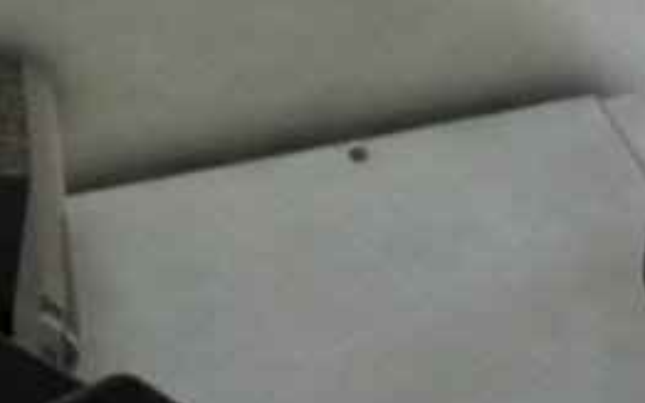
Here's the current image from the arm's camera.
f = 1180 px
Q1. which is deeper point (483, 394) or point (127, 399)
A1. point (483, 394)

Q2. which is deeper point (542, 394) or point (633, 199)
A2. point (633, 199)

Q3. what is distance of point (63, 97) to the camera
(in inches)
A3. 20.9

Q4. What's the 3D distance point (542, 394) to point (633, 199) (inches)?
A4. 4.6

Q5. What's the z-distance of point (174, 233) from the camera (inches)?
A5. 21.1

